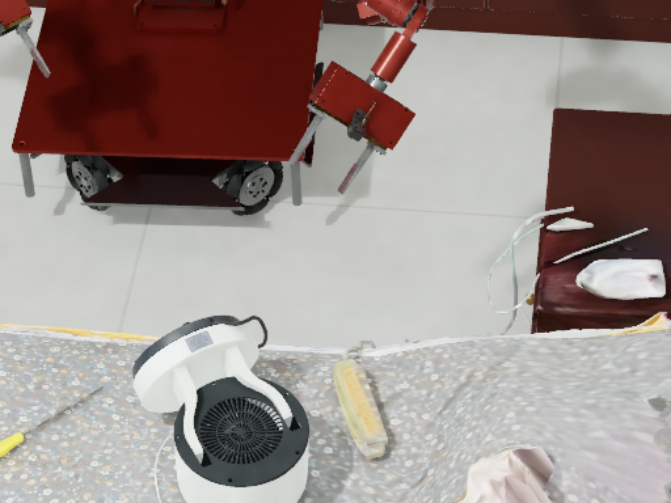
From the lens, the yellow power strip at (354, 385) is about 3.76 m away.
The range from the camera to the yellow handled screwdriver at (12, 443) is 3.71 m.
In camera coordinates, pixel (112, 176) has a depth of 4.78 m.
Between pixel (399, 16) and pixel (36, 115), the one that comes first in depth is pixel (399, 16).
